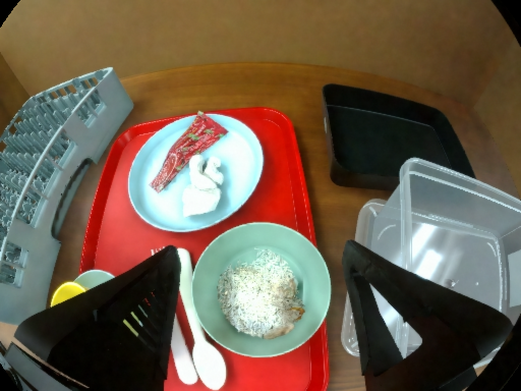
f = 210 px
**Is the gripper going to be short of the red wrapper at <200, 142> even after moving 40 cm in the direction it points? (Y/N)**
N

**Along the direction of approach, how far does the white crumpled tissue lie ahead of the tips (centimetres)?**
14.8 cm

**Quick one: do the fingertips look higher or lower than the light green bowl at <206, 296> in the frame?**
higher

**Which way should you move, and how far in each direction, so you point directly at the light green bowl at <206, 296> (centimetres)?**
left: 5.1 cm / down: 9.9 cm

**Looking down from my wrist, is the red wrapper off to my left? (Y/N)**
Y

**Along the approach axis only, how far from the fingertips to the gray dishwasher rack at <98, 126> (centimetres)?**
24.8 cm

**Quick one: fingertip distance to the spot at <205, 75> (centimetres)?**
44.7 cm

